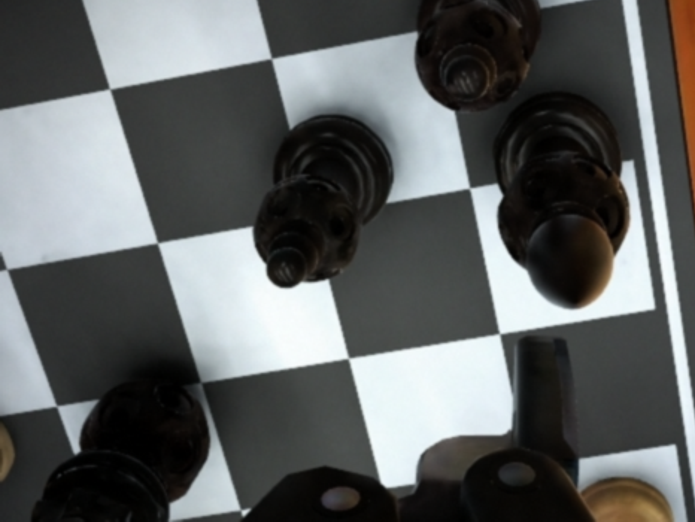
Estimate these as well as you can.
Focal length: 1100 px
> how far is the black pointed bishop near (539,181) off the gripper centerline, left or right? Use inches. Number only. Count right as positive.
-0.8
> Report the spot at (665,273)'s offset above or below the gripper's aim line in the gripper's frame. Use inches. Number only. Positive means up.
-0.9
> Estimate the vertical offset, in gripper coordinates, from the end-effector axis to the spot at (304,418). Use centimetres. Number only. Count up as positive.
-6.4
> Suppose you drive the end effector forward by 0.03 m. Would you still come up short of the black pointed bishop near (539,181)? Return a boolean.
true
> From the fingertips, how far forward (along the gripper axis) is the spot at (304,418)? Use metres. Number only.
0.108
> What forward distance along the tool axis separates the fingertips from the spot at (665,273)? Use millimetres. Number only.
107
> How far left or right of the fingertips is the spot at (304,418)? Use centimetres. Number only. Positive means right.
-7.9
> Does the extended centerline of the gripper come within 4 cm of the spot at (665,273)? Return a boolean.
true
